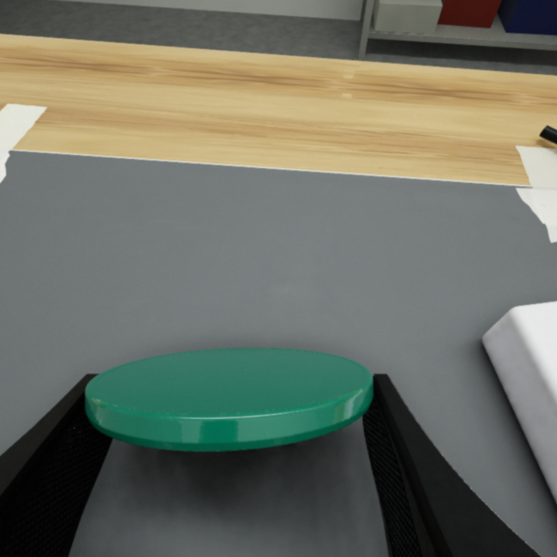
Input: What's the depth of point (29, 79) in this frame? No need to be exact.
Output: 30 cm
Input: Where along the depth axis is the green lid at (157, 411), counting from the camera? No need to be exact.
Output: 8 cm
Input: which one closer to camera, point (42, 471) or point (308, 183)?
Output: point (42, 471)
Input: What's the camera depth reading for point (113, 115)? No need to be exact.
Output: 27 cm
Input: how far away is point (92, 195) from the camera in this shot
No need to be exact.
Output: 22 cm
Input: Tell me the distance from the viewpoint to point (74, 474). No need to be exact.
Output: 10 cm
